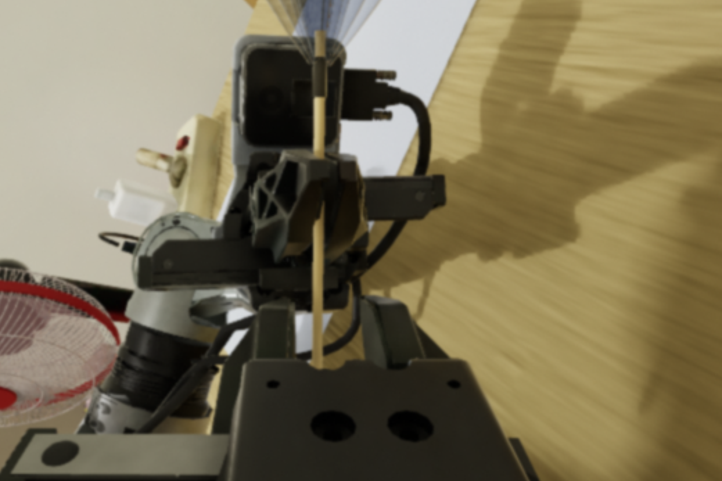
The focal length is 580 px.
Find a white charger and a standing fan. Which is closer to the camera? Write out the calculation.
White charger: at (128, 200), depth ≈ 55.1 cm
Standing fan: at (13, 331), depth ≈ 91.6 cm
Depths: 55.1 < 91.6
Answer: white charger
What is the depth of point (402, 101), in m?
0.259
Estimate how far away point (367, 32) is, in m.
0.428
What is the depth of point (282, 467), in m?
0.068
